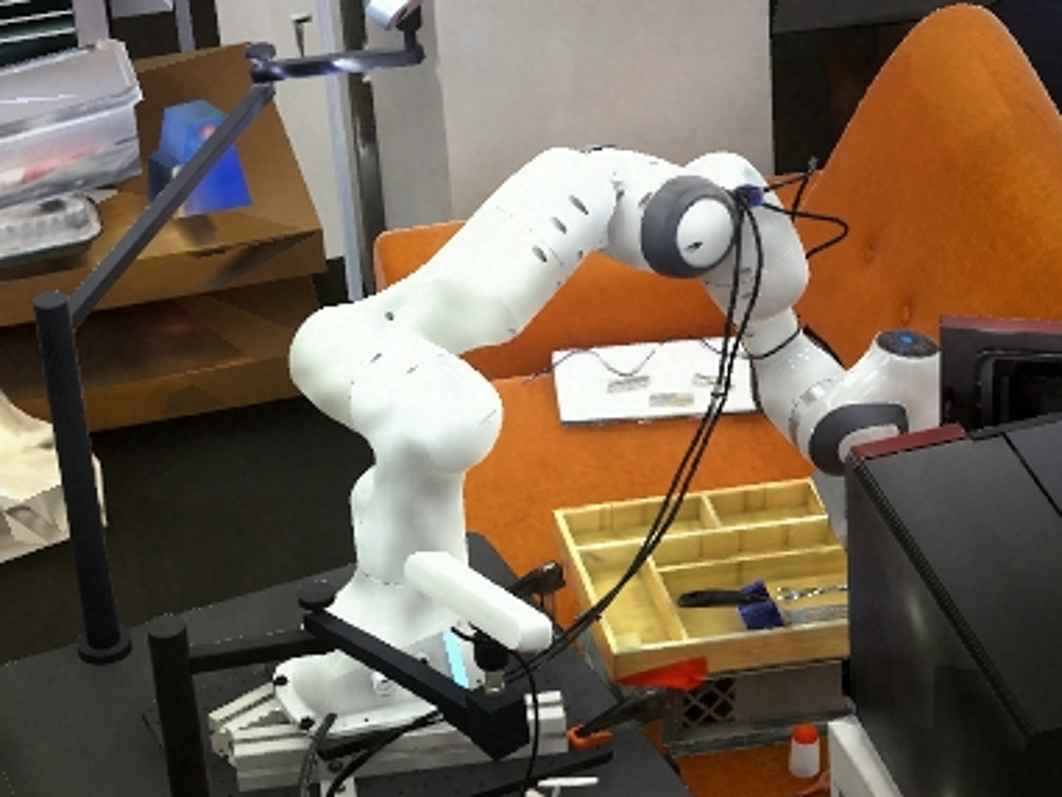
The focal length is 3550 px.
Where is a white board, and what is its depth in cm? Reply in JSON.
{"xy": [609, 374], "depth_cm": 477.1}
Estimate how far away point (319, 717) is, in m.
3.536
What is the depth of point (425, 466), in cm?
336.5
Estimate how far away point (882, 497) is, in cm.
281.6
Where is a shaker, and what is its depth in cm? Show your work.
Location: (804, 745)
Opposite edges: (804, 724), (804, 777)
Span in pixels = 777 − 724 = 53 px
Real span ≈ 6.2 cm
Distance = focal length × real span ÷ span in pixels = 3550 × 6.2 ÷ 53 = 415.3 cm
